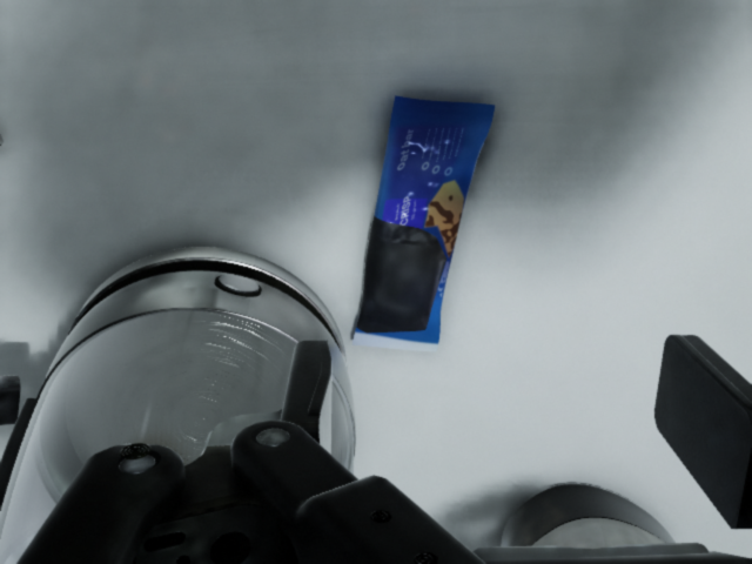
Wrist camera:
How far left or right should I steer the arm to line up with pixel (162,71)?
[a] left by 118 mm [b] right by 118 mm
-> a
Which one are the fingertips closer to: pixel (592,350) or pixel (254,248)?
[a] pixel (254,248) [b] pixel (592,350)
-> a
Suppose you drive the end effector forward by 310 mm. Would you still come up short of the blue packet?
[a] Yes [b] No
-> b
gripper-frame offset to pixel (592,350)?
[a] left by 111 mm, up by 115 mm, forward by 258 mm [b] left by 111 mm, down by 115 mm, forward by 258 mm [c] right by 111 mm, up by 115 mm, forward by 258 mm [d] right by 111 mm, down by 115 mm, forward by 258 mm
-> d
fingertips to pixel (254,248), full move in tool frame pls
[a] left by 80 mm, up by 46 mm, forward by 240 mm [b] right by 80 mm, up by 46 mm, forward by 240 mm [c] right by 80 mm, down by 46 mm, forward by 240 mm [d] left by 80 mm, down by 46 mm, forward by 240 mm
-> d
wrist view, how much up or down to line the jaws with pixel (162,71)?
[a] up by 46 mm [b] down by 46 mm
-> a
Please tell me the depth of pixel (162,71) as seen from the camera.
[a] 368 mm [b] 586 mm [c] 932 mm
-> a
